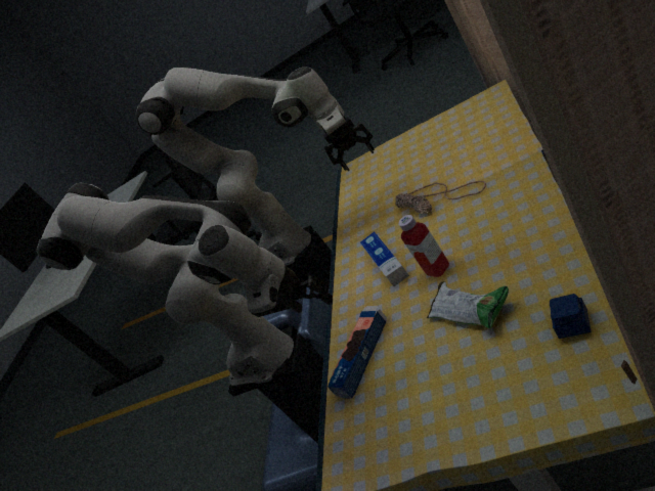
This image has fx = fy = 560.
does the spot at pixel (654,132) sit closer to the lens than the blue cookie box at (350,367) does
Yes or no?
=> Yes.
does the red bottle at (429,250) sit closer to the lens than the dark blue block at (565,312) does
Yes or no?
=> No.
does the spot at pixel (497,476) sit closer to the lens than the spot at pixel (591,71) does
Yes or no?
=> No.
does the spot at pixel (403,476) sit closer to the lens than the spot at pixel (248,380) does
Yes or no?
=> Yes.
does the spot at pixel (127,215) sit closer to the lens than the spot at pixel (587,11) does
Yes or no?
=> No.
